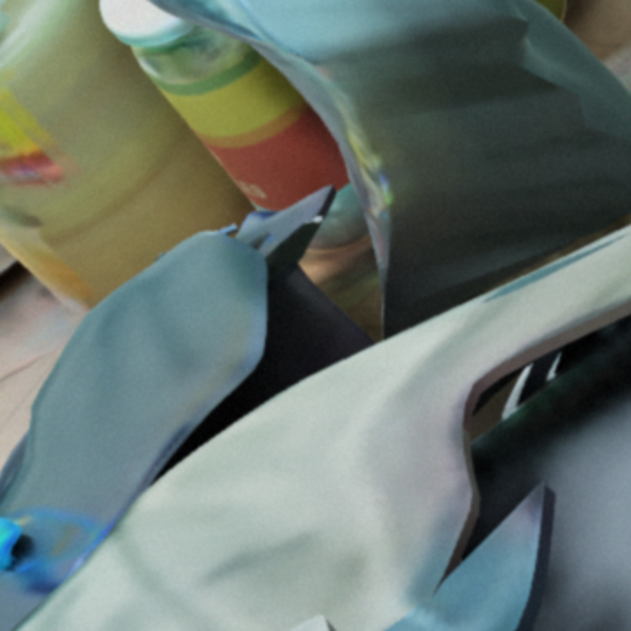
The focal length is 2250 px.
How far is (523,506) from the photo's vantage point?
0.493 meters

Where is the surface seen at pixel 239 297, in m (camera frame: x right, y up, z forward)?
(-0.025, 0.006, 0.758)

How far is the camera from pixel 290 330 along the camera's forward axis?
800 millimetres

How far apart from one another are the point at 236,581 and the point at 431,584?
6.8 cm

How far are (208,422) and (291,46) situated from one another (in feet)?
0.564

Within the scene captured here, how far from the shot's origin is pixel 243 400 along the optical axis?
0.816 metres

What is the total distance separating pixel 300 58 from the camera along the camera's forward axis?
713mm

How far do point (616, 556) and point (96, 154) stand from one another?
416mm

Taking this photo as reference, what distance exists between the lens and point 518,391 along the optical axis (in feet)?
1.999

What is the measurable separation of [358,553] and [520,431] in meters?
0.064

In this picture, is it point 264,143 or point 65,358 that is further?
point 264,143

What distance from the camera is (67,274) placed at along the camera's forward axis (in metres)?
0.929

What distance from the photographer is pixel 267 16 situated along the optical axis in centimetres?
70.3

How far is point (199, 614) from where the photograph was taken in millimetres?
551

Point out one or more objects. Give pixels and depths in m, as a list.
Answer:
- pale irregular sheet (171, 619): 0.558 m

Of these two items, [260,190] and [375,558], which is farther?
[260,190]

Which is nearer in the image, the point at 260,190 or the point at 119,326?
the point at 119,326

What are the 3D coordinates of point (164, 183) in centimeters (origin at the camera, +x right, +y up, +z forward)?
(-6.1, 5.3, 90.4)
